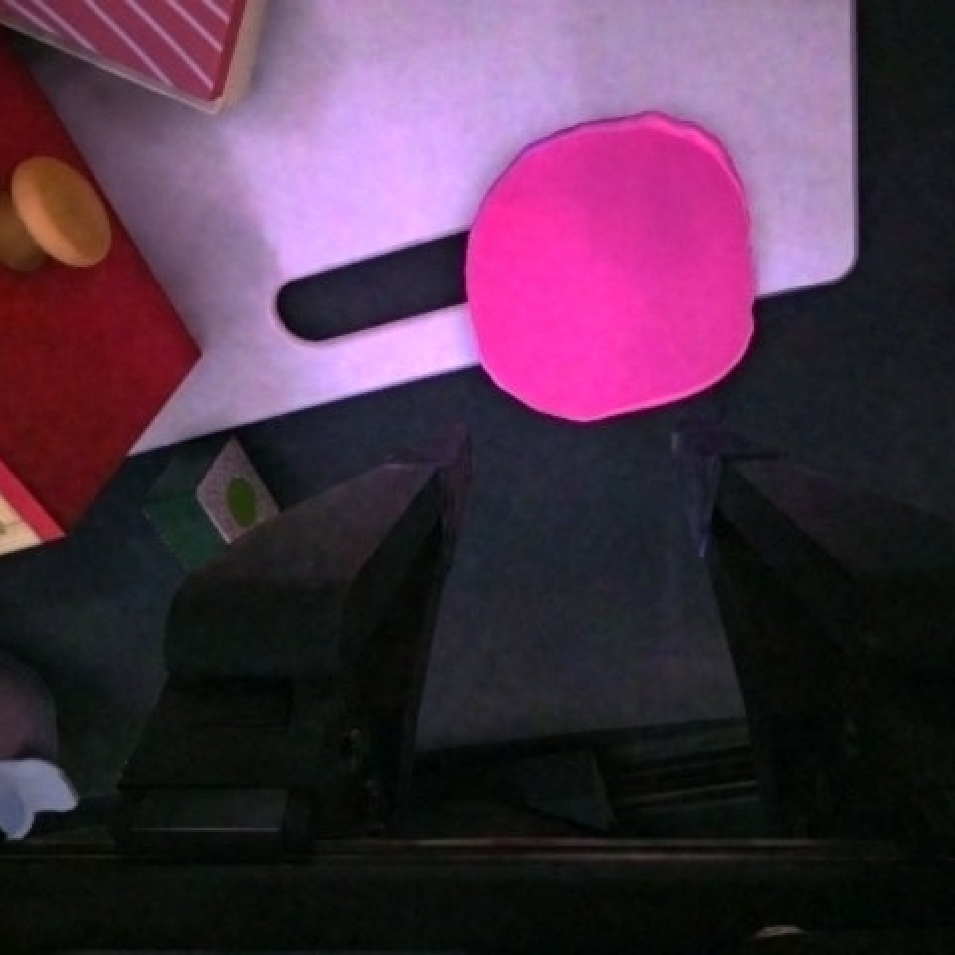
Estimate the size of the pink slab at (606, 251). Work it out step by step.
True span ≈ 8.9 cm
Endpoints: (585, 123), (634, 409)
Span in the image = √((634 − 585)² + (409 − 123)²) = 290 px
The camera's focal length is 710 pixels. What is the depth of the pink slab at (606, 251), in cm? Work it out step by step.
Distance from the camera = focal length × true span / span in the image = 710 × 8.9 / 290 = 21.8 cm
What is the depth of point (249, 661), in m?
0.08
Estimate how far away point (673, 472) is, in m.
0.15
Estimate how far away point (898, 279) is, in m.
0.22
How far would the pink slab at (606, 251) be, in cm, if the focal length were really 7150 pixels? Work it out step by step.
Distance from the camera = focal length × true span / span in the image = 7150 × 8.9 / 290 = 219.4 cm
